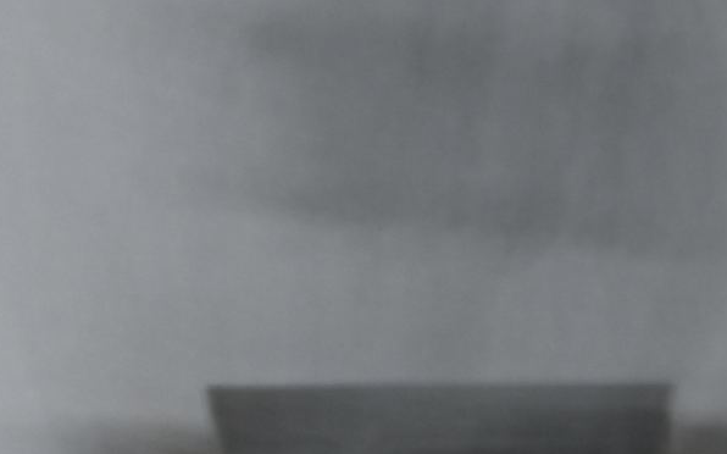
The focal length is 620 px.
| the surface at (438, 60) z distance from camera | 0.064 m |
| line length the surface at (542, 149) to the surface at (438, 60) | 0.015 m |
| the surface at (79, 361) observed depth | 0.083 m |
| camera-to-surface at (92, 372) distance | 0.084 m |
